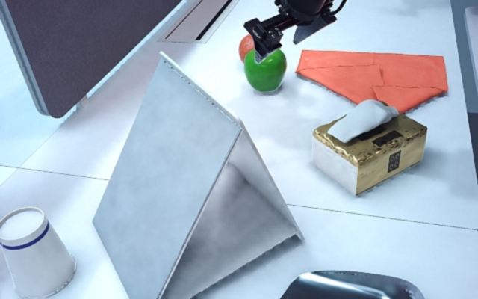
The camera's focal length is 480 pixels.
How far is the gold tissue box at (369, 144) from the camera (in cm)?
67.8
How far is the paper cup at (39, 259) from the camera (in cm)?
56.8
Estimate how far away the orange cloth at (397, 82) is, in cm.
86.2
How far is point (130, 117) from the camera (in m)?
0.882
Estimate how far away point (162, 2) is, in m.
1.190
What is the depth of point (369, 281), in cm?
52.0
